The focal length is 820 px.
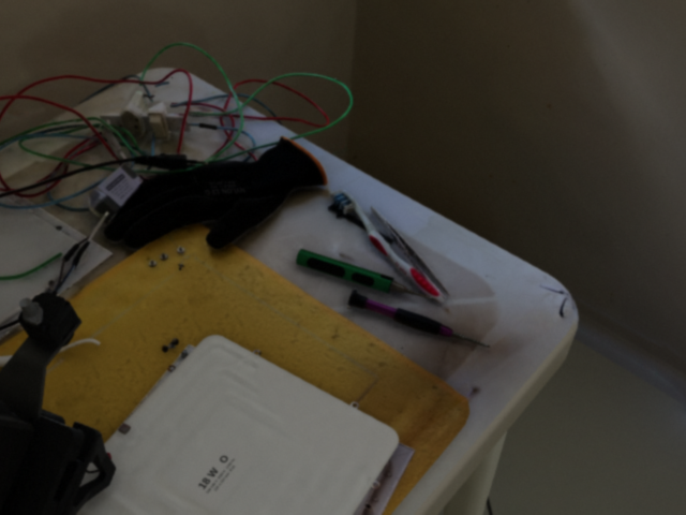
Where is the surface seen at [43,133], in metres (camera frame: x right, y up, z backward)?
(-0.316, 0.131, -0.870)

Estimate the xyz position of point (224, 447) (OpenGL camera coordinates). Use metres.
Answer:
(-0.092, -0.149, -0.640)

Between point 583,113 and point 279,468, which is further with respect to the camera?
point 583,113

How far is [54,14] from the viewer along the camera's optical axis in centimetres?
103.6

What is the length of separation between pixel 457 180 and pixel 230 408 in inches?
42.20

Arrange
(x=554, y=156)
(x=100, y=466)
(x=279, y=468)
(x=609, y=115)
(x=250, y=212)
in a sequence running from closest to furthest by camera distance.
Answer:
1. (x=100, y=466)
2. (x=279, y=468)
3. (x=250, y=212)
4. (x=609, y=115)
5. (x=554, y=156)

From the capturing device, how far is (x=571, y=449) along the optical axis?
4.871ft

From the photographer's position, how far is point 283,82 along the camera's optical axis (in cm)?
150.4

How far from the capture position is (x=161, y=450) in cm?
63.7

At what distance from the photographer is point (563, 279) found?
1.602m

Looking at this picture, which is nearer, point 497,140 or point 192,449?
point 192,449

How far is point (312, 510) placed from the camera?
0.608 meters

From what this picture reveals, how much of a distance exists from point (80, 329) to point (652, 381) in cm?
121.0

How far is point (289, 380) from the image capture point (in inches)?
27.12

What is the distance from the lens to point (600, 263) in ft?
4.972

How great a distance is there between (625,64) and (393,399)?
81.6 cm

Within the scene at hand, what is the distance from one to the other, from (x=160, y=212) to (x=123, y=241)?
0.046 meters
